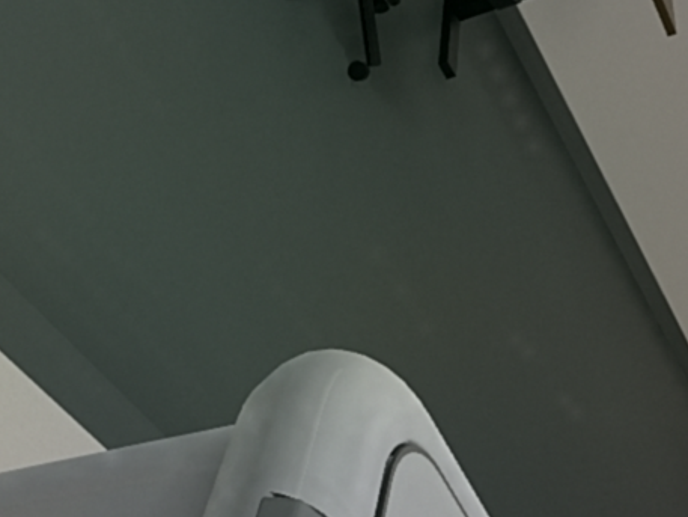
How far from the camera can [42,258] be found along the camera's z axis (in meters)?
1.856

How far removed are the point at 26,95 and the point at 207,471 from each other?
1.760m

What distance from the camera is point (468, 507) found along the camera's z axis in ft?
0.904

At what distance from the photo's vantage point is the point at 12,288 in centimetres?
177.3

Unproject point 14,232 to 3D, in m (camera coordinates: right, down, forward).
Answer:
(-0.512, -0.039, 1.807)

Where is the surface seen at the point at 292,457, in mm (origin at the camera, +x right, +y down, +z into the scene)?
(-10, 37, 221)

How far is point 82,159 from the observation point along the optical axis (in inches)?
79.10

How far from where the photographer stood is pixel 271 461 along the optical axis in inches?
8.67

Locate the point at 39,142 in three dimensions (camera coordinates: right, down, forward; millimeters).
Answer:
(-502, -191, 1914)

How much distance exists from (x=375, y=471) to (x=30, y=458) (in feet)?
1.438

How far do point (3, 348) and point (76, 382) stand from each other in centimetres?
16.7

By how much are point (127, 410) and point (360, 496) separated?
178.5 centimetres

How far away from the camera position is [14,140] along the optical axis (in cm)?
185.6

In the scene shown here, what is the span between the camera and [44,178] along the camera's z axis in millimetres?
1904

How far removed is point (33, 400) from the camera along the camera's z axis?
645 millimetres

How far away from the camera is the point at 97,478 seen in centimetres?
26.6
